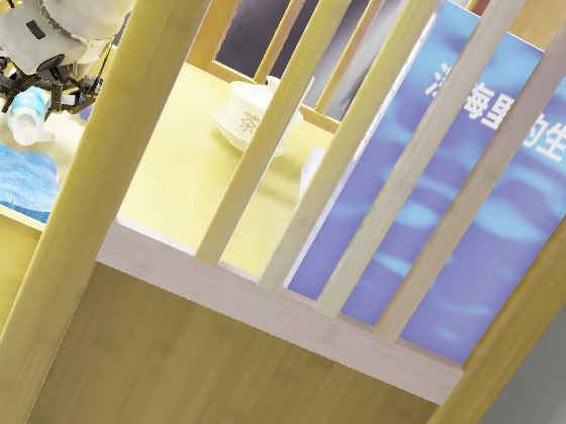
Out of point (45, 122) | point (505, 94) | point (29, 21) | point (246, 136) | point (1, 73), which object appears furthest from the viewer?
point (45, 122)

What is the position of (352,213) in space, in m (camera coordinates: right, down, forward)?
(0.052, 0.001, 0.532)

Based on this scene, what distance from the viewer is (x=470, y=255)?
54.4cm

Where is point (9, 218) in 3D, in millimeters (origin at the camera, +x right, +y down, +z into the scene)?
(-205, 5, 544)

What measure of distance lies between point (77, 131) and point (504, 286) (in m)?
0.656

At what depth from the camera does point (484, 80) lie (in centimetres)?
48.9

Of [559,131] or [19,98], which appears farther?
[19,98]

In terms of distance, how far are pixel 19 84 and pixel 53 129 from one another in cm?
11.3

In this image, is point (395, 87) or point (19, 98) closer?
point (395, 87)

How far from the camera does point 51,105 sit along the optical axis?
902 mm

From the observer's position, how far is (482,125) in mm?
502

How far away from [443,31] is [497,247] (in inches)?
6.80

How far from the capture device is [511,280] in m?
0.551

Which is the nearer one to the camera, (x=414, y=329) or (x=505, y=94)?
(x=505, y=94)

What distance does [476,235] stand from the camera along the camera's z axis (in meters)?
0.537

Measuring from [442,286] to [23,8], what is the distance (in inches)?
20.10

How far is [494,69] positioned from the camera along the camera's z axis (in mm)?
486

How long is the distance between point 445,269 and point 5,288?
13.50 inches

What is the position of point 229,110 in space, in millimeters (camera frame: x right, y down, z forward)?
(-61, -118, 823)

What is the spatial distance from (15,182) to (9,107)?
0.280 m

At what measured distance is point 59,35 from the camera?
0.746 m

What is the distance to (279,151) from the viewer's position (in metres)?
0.849

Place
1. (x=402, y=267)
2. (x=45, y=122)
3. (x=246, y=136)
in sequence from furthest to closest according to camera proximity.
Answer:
1. (x=45, y=122)
2. (x=246, y=136)
3. (x=402, y=267)
